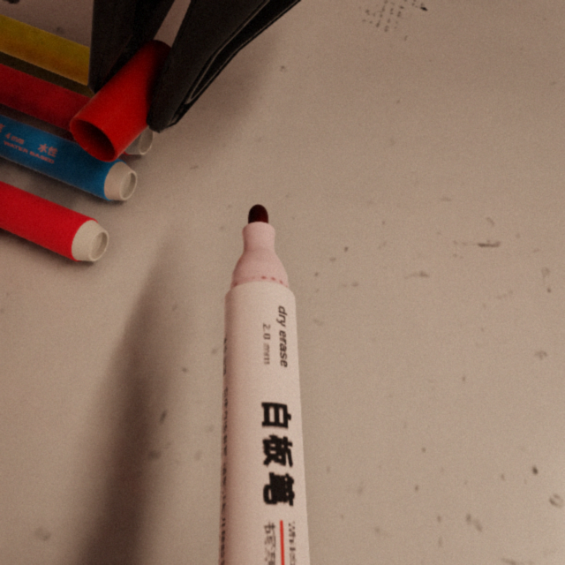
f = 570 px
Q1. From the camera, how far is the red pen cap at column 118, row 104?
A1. 0.16m

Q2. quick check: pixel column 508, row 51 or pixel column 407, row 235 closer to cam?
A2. pixel column 407, row 235

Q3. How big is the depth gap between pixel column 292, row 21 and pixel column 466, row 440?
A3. 0.11m

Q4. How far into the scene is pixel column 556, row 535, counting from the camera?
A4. 0.16m

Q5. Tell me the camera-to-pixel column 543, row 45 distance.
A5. 0.28m

